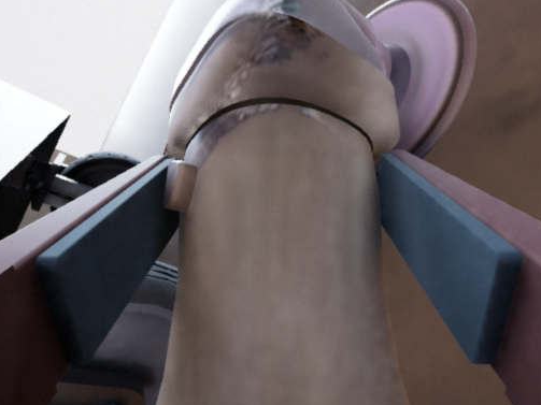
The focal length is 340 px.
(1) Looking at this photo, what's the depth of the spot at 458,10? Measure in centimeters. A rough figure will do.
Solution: The depth is 13 cm.
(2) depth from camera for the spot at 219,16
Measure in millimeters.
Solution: The spot at 219,16 sits about 91 mm away.
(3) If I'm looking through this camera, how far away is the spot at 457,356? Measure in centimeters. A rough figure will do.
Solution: It's roughly 15 cm from the lens.
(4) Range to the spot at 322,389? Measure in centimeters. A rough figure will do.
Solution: Close to 6 cm.
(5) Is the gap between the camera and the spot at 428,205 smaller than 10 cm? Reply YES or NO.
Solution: YES
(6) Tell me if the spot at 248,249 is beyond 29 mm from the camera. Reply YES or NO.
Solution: YES
